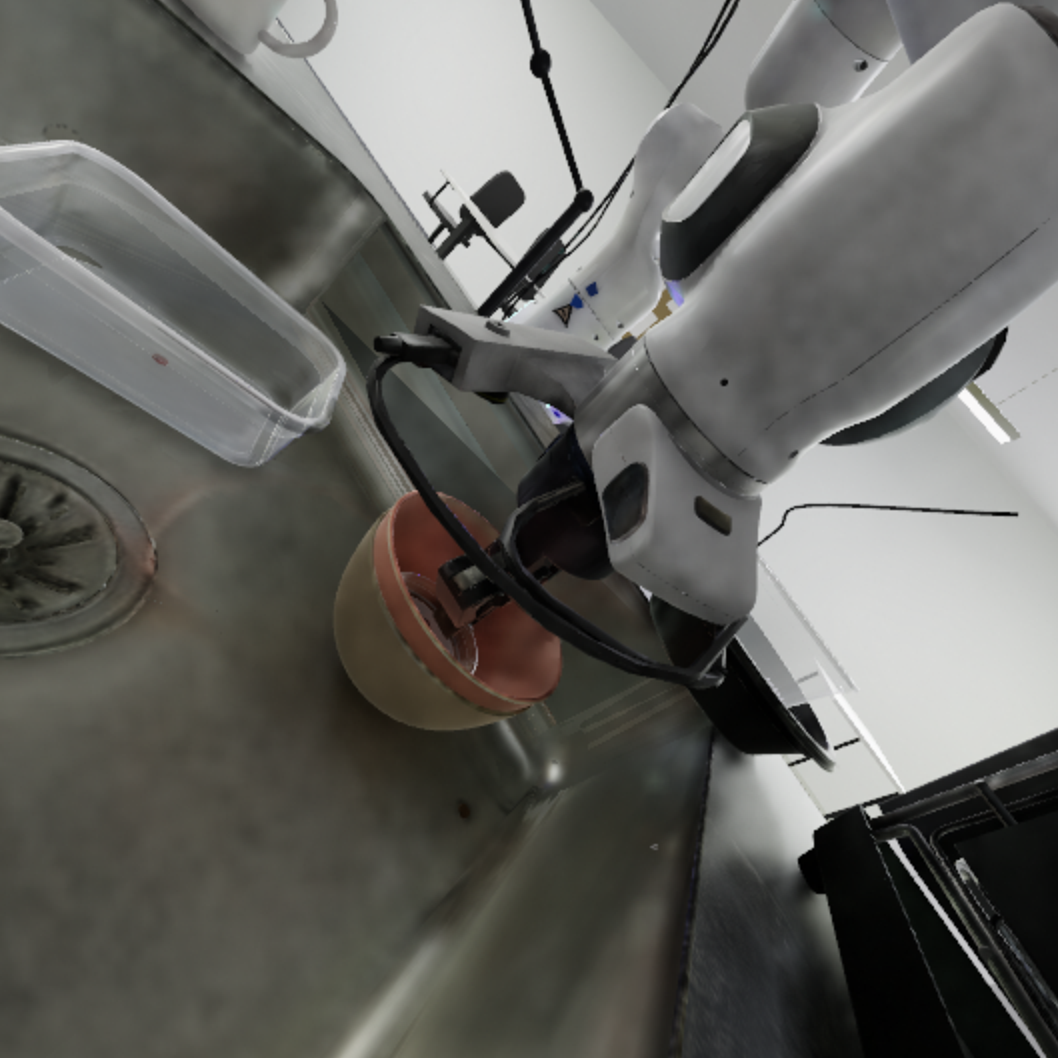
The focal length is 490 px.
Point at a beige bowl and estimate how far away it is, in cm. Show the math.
Position in the image: (355, 629)
Endpoints: (348, 562), (467, 727)
Size in pixels = sqrt((467 - 348)^2 + (727 - 562)^2) = 203 px
Actual size: about 11.3 cm
Depth = focal length * actual size / size in pixels = 490 * 11.3 / 203 = 27.3 cm
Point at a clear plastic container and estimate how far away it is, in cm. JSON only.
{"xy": [223, 333], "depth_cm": 37.5}
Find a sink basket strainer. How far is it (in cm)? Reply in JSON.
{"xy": [21, 551], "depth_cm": 22.2}
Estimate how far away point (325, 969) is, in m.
0.20
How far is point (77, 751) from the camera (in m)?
0.18
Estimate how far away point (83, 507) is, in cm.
24.4
